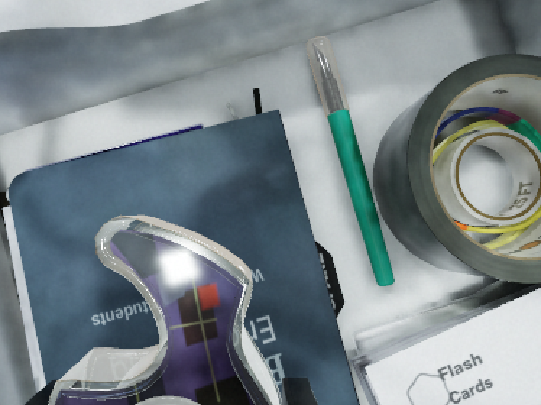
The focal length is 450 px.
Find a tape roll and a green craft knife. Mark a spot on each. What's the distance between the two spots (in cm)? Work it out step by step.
Tape roll: pixel (185, 268), depth ≈ 9.6 cm
Green craft knife: pixel (343, 146), depth ≈ 22.9 cm
Offset across the image ≈ 7.4 cm
Depth offset = 22.9 - 9.6 = 13.3 cm
Straight-line distance = √(offset across the image² + depth offset²) = √(7.4² + 13.3²) = 15.2 cm
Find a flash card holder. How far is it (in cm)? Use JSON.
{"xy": [427, 316], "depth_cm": 22.3}
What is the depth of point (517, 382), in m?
0.193
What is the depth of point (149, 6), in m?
0.172
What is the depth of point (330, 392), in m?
0.202
